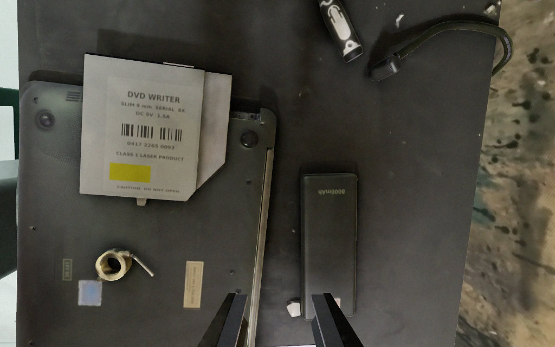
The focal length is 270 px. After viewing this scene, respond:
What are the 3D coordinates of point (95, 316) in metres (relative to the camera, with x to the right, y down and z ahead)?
(-0.182, 0.143, 0.271)

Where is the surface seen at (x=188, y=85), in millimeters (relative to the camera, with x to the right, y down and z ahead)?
(-82, -81, 249)

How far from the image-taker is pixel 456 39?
0.311 meters

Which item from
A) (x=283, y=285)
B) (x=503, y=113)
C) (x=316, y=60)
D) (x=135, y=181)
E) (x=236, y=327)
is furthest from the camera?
(x=503, y=113)

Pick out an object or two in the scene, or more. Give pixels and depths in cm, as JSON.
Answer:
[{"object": "black power bank", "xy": [331, 206], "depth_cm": 29.6}, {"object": "cream ring clamp", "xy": [126, 262], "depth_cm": 25.6}, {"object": "silver optical drive", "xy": [171, 119], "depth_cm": 25.0}, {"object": "black cable", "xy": [385, 69], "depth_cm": 26.8}]

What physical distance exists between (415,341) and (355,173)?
0.236 m

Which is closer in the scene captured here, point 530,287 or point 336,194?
point 336,194

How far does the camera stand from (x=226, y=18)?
11.00 inches

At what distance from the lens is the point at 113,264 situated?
0.877 ft

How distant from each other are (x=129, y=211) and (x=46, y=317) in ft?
0.435

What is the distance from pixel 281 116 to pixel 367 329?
0.923 ft

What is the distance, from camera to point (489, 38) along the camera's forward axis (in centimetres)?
31.6

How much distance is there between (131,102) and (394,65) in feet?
0.825

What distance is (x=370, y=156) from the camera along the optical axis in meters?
0.314

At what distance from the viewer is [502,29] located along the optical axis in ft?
0.991

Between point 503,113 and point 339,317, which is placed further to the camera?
point 503,113

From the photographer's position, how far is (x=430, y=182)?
32.6 cm

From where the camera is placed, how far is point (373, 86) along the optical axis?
1.002 feet
